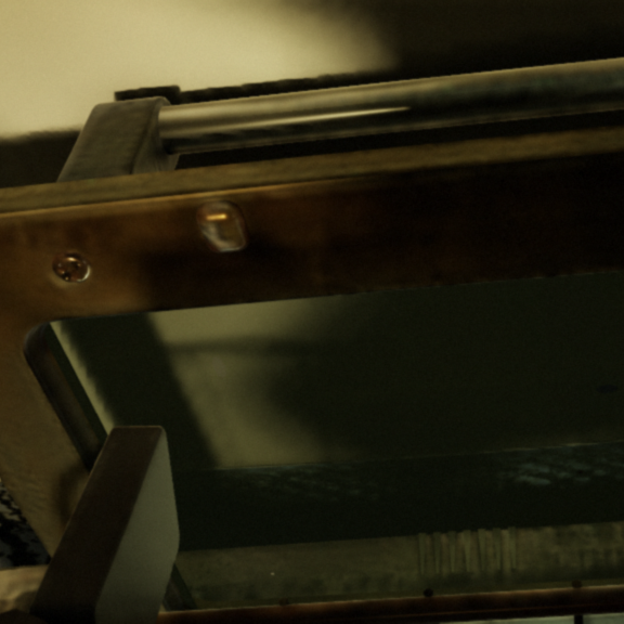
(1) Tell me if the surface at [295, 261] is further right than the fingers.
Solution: no
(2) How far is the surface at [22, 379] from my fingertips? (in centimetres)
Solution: roughly 13.4 cm
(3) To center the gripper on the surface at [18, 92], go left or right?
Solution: left
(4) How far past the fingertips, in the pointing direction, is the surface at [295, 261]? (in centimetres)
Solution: roughly 7.5 cm
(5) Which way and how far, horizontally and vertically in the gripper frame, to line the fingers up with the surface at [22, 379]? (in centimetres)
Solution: 9.4 cm left, 4.2 cm down
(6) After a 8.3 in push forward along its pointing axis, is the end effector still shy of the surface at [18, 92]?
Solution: no
